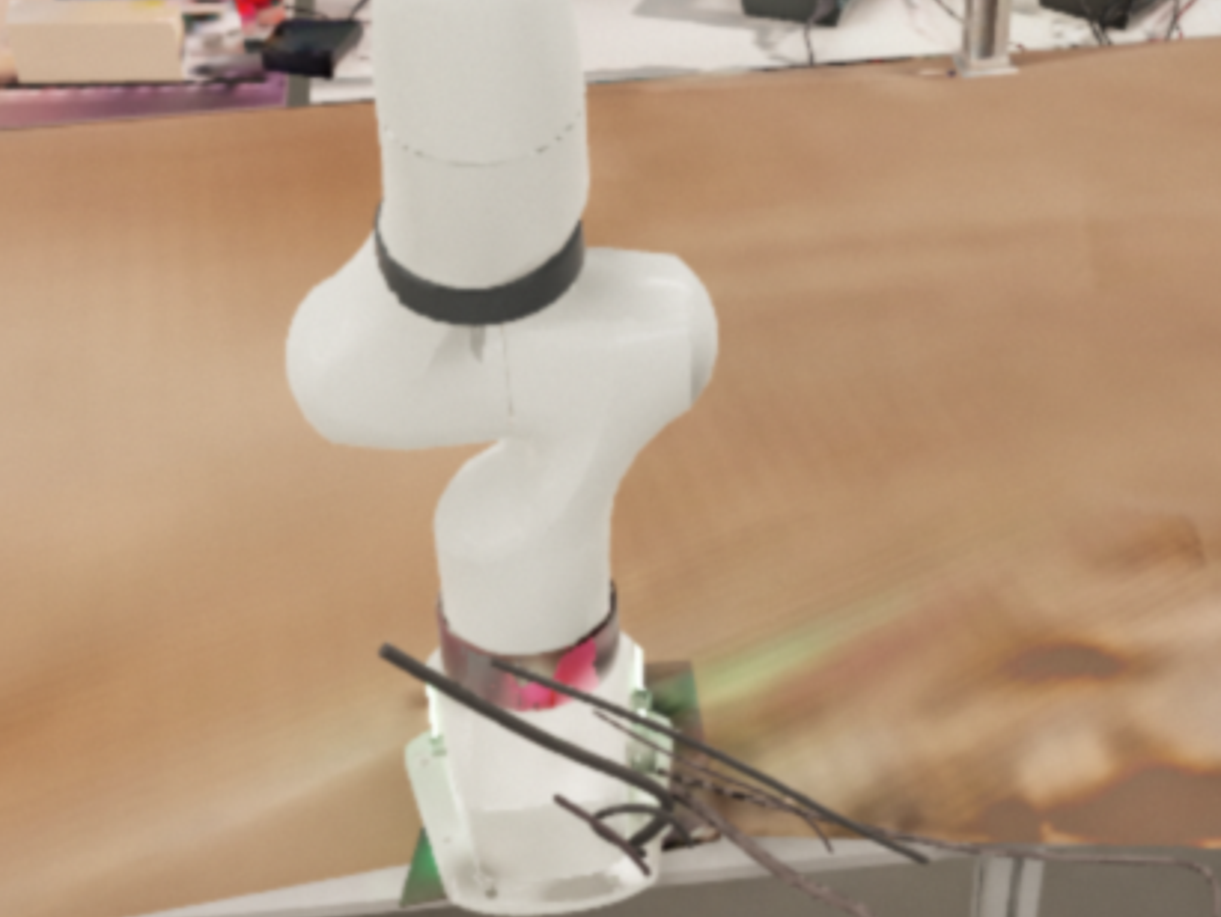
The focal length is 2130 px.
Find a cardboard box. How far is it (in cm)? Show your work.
Pixel: (141, 43)
Opposite edges: (9, 41), (187, 41)
Apparent size = 187 - 9 = 178 px
Physical size ~ 19.0 cm
Depth = focal length * physical size / apparent size = 2130 * 19.0 / 178 = 227.4 cm
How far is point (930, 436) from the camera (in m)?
1.765
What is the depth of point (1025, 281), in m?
1.936
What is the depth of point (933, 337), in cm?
187.3
